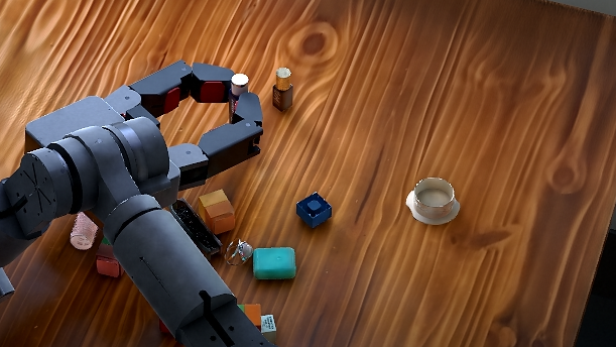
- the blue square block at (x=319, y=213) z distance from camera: 8.4 feet
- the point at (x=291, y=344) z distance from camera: 8.0 feet
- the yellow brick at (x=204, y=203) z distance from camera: 8.3 feet
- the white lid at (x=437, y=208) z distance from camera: 8.4 feet
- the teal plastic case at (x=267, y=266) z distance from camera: 8.2 feet
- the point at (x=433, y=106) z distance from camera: 8.9 feet
